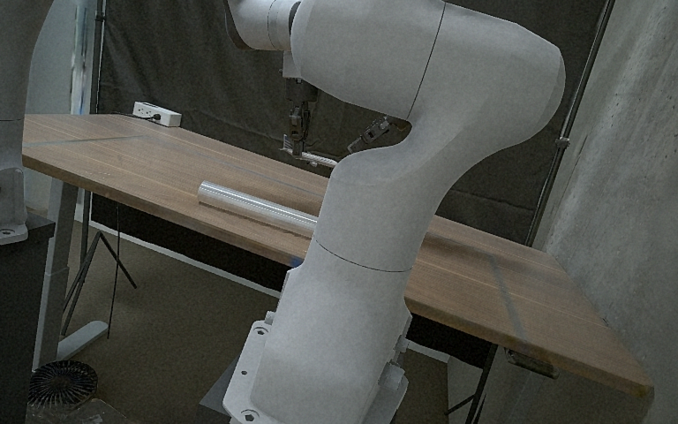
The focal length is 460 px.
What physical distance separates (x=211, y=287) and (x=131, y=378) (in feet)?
2.611

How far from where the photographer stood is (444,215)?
1.510 metres

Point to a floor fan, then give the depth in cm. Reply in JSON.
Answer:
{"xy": [77, 390], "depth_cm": 142.8}

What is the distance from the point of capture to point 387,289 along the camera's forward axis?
0.439 metres

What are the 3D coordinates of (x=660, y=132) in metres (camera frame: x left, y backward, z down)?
(-0.732, -1.037, -0.182)

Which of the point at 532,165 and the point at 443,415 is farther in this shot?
the point at 443,415

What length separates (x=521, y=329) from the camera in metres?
0.798

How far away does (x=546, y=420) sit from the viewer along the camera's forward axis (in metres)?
1.071

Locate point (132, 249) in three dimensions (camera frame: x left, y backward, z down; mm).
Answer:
(1143, -2529, 208)

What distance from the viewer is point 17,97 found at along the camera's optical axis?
539 millimetres

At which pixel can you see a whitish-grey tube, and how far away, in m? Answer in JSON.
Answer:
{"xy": [274, 215], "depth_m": 0.909}

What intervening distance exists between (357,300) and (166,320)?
70.92 inches

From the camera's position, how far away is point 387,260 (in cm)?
43.0

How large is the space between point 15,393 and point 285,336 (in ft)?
1.790

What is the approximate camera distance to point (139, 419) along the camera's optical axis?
57.70 inches

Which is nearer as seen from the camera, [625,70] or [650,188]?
[650,188]

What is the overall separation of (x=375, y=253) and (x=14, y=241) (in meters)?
0.450

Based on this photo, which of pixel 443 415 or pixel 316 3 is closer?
pixel 316 3

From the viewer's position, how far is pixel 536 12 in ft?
4.458
